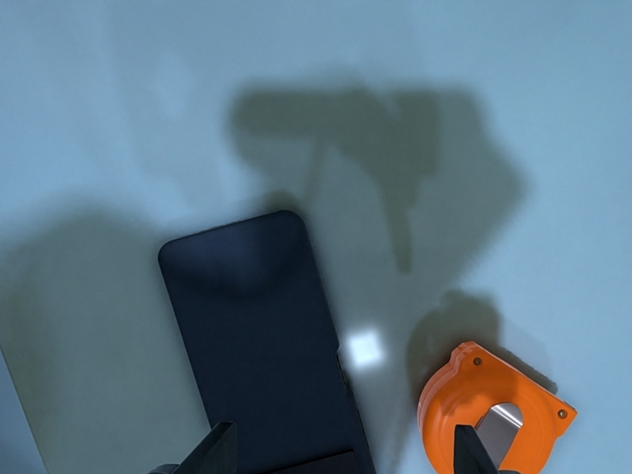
Work out how far the black phone located at (284, 467) is from the camera's viewpoint. Round it.
0.20 meters
Is the gripper lined up with the black phone located at (284, 467) to within 0.03 meters? Write 1 for yes and 0 for no.
0
move needed by the fingertips to reach the spot at pixel (82, 44), gripper frame
Round it.
0.15 meters left / 0.19 meters up / 0.05 meters forward
How much approach distance remains between the fingertips and the spot at pixel (309, 203)? Round it.
0.05 meters
